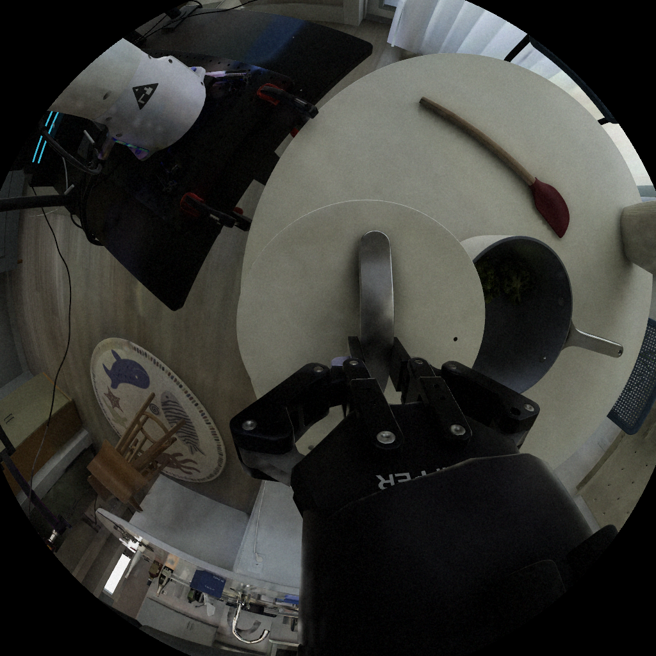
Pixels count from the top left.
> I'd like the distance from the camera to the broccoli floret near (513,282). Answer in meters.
0.269 m
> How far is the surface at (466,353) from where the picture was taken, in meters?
0.184 m
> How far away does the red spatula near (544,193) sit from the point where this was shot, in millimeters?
239 mm
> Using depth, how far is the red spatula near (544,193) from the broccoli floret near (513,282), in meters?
0.178 m
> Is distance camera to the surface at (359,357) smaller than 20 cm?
yes
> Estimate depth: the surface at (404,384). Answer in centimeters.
13.1 cm
